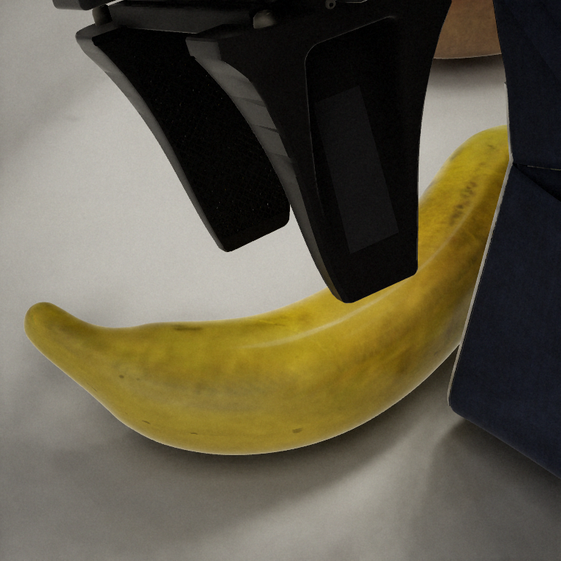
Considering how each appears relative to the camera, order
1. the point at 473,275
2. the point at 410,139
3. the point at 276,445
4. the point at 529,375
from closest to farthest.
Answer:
the point at 410,139
the point at 529,375
the point at 276,445
the point at 473,275

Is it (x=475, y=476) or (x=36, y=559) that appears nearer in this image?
(x=36, y=559)

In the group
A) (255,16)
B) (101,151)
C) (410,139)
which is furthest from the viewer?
(101,151)

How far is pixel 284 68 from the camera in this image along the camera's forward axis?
0.240 meters

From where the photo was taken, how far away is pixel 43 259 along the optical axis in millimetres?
398

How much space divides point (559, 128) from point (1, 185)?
0.239m

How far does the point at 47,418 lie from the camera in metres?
0.341

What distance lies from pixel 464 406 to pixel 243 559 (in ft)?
0.240

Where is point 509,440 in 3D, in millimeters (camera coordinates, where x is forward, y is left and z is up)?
(315, -61, -42)

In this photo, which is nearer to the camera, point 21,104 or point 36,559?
point 36,559

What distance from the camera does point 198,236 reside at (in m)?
0.408

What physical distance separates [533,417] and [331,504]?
5.9cm

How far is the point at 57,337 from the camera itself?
1.051 ft

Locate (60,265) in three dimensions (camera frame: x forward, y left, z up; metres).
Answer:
(0.395, 0.074, 0.005)

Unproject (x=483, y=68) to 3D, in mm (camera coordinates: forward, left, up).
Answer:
(498, -86, 89)

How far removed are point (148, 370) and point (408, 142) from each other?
0.091 metres

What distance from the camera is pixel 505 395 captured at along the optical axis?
1.006 feet

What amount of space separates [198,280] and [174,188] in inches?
2.12

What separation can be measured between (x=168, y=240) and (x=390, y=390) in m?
0.115

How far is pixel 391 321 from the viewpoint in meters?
0.319

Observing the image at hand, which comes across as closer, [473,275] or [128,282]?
[473,275]

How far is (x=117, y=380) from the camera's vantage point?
12.18 inches

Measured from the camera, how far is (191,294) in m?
0.384
